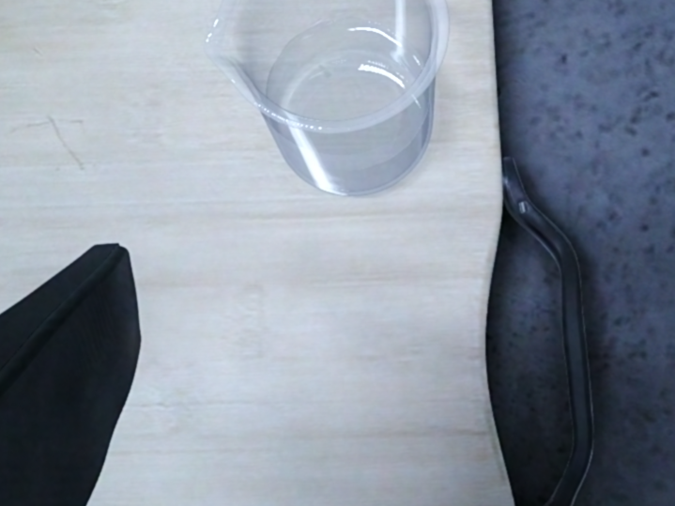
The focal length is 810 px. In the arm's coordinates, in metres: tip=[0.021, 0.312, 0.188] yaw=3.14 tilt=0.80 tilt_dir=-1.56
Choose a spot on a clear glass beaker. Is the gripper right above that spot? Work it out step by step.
Clear glass beaker: at (363, 125)
Where the gripper would land: (415, 348)
Error right in the image ≈ -0.011 m
Error up in the image ≈ 0.038 m
Image right, in the arm's axes = (cos(yaw), sin(yaw)) = (cos(3.14), sin(3.14)) = (-1.000, 0.002)
Image up, in the arm's axes = (-sin(yaw), cos(yaw)) = (-0.002, -1.000)
Move = error right × image right + error up × image up = -0.011 × (-1.000, 0.002) + 0.038 × (-0.002, -1.000) = (0.011, -0.038) m
Goal = tip + move = (0.021, 0.312) + (0.011, -0.038) = (0.032, 0.274) m
Distance to move = √(0.011² + (-0.038)²) = 0.040 m
Lined up (within 0.02 m)? 0.040 ≥ 0.02, so no
